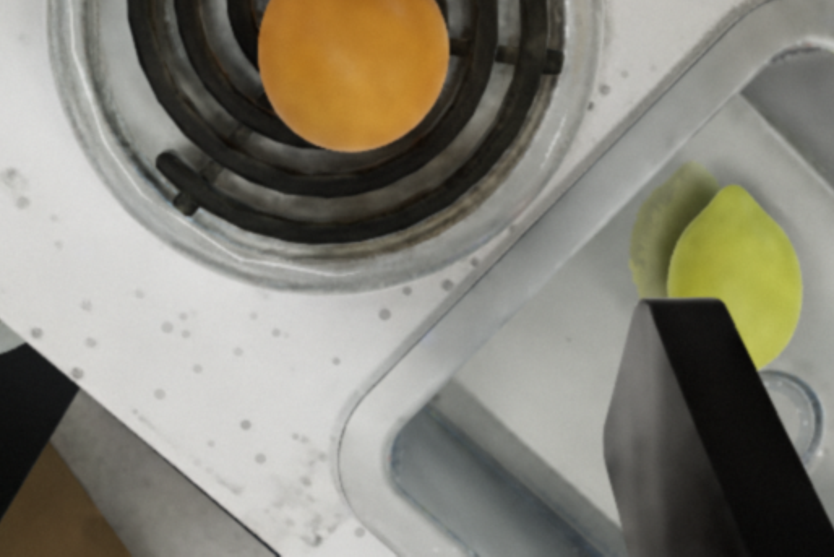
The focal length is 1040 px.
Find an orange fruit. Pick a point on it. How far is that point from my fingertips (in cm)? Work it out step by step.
Where the fingertips would meet: at (224, 301), depth ≈ 11.0 cm
Orange fruit: at (333, 34), depth ≈ 20.5 cm
Forward = object depth − fingertip depth = 20.5 − 11.0 = 9.5 cm
Right of the fingertips ≈ 1.2 cm
Down from the fingertips ≈ -4.4 cm
Total distance = √(forward² + right² + down²) = √(9.5² + 1.2² + (-4.4)²) = 10.5 cm
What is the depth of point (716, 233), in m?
0.308
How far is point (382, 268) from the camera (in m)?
0.257
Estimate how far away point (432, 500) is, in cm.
29.0
